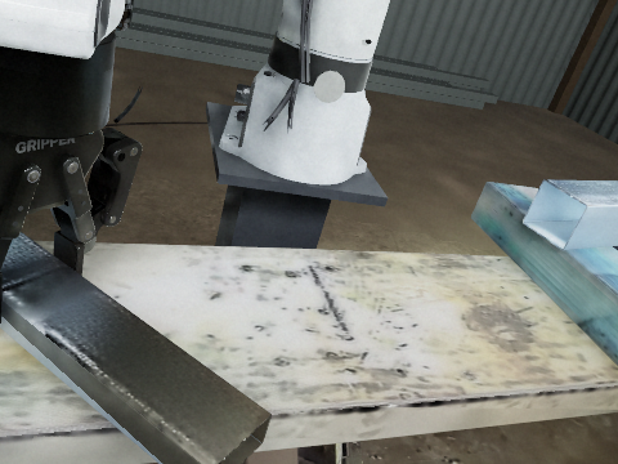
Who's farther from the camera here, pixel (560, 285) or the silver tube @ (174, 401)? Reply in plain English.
The more distant is pixel (560, 285).

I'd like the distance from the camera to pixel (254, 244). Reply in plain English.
744 mm.

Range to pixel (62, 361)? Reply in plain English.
The camera is 309 mm from pixel (62, 361).

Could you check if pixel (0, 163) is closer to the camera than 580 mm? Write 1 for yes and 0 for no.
1

